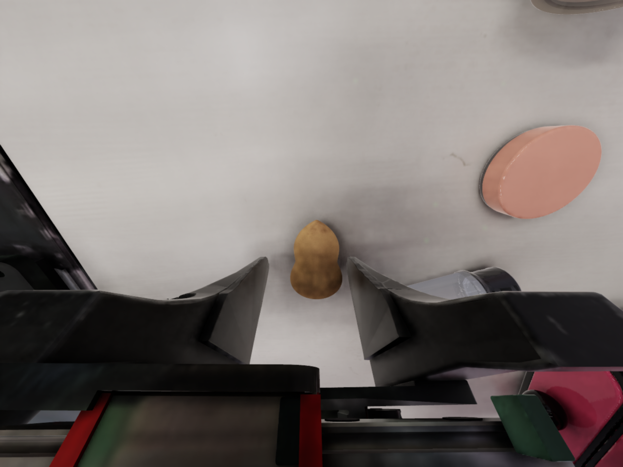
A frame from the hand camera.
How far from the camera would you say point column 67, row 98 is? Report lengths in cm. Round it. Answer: about 12 centimetres
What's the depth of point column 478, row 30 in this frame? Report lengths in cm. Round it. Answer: about 10 centimetres
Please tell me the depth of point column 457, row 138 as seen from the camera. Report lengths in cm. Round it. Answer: about 12 centimetres
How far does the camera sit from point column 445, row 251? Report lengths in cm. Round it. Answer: about 16 centimetres
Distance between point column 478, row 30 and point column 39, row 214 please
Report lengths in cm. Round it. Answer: about 32 centimetres
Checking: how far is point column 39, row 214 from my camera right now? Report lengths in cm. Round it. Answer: about 15 centimetres
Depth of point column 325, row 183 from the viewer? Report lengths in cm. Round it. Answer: about 14 centimetres
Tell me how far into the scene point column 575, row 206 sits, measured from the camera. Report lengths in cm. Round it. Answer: about 14 centimetres
